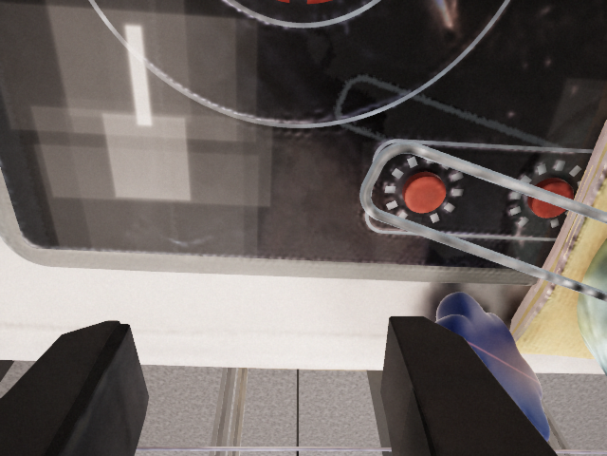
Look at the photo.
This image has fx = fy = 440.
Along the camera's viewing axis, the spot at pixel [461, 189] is 0.126 m out.
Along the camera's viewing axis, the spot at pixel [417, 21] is 0.104 m out.
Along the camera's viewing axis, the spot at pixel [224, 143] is 0.118 m out.
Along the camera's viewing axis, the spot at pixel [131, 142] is 0.117 m out.
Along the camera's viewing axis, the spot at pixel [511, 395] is 0.121 m out.
